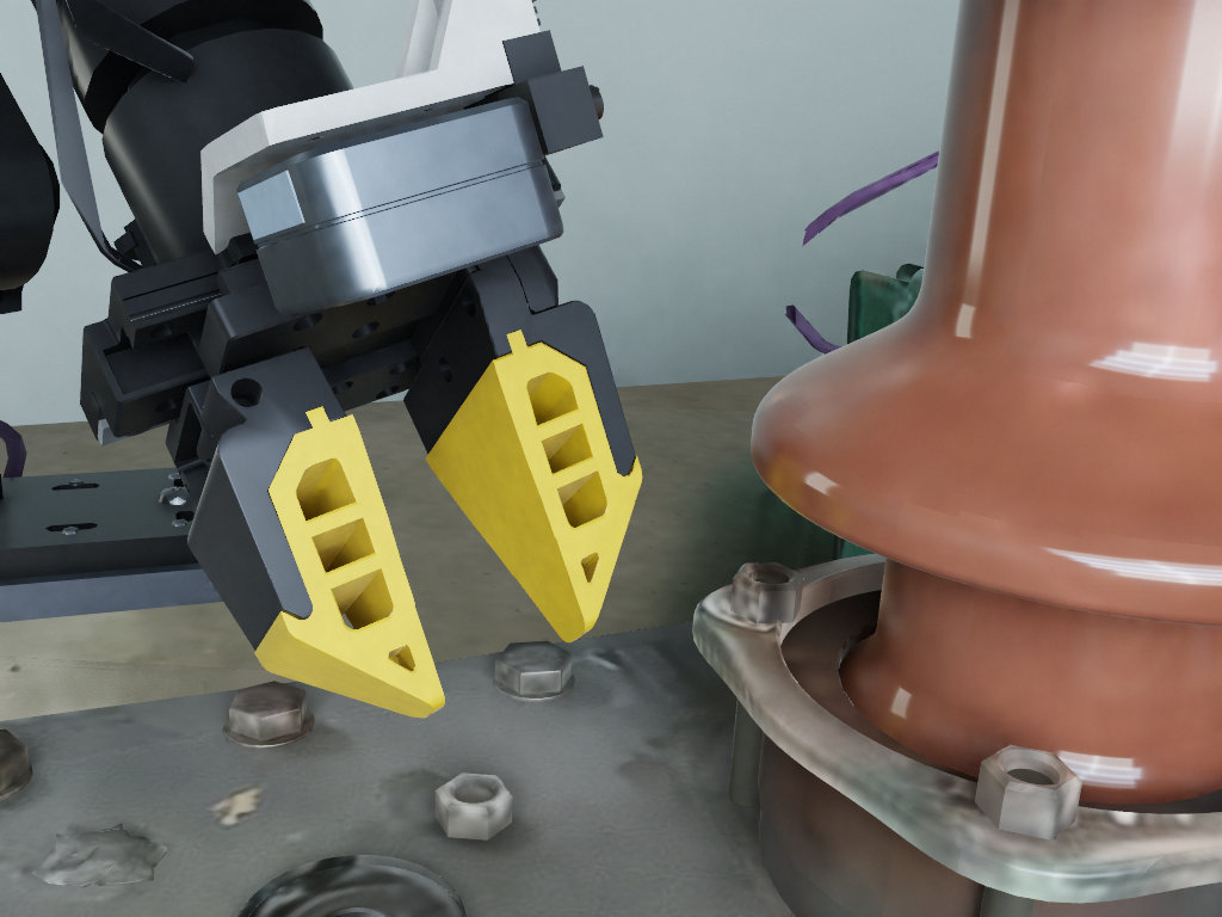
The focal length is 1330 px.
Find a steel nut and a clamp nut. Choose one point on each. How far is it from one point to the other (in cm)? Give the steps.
Steel nut: pixel (479, 801), depth: about 30.5 cm
Clamp nut: pixel (753, 594), depth: about 29.2 cm
Offset in the image plane: about 7.9 cm
Depth offset = 30.5 - 29.2 = 1.3 cm
Straight-line distance = sqrt(offset in the image plane^2 + depth offset^2) = sqrt(7.9^2 + 1.3^2) = 8.0 cm
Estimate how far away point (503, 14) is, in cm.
22.0
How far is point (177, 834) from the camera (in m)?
0.293
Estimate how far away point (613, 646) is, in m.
0.391
